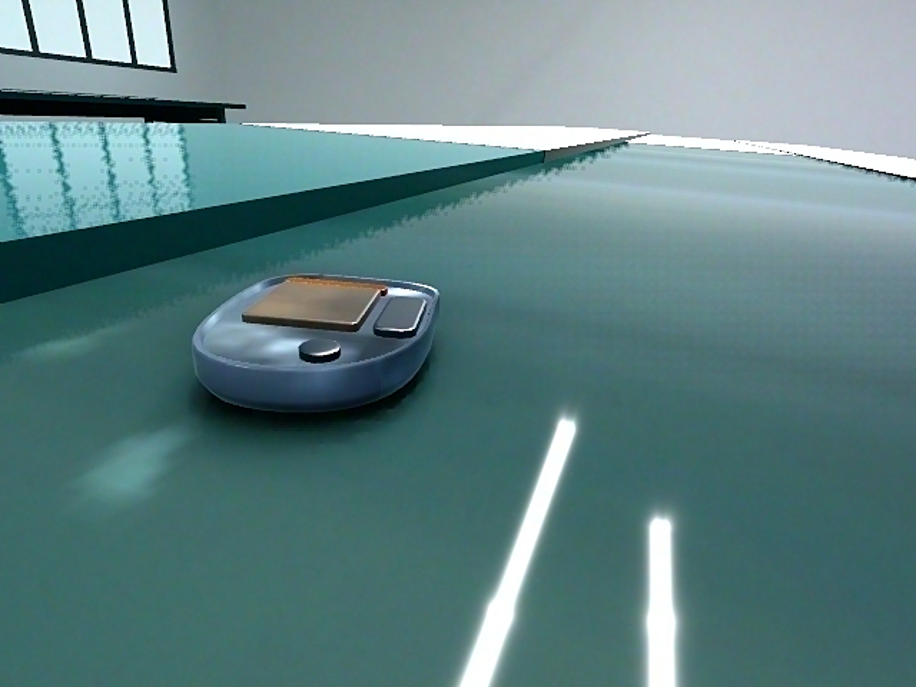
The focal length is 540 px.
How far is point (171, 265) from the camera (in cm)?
13.5
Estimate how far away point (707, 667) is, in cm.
4.3
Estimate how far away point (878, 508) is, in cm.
6.4
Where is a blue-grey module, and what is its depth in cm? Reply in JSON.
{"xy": [342, 321], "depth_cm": 8.3}
